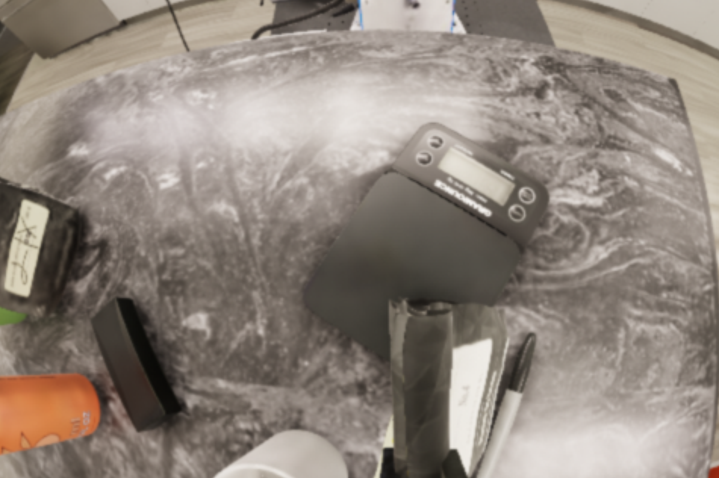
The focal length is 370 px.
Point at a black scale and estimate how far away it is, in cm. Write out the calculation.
Location: (392, 245)
Edges: (360, 202), (500, 296)
Span in pixels = √((500 − 360)² + (296 − 202)²) = 169 px
Actual span ≈ 12.8 cm
Distance = focal length × actual span / span in pixels = 370 × 12.8 / 169 = 28.0 cm
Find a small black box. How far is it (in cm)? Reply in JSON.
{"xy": [129, 366], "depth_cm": 26.0}
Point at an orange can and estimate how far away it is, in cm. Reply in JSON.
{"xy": [58, 416], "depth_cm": 21.2}
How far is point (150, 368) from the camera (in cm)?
26.9
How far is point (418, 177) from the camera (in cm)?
30.1
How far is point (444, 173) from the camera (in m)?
0.30
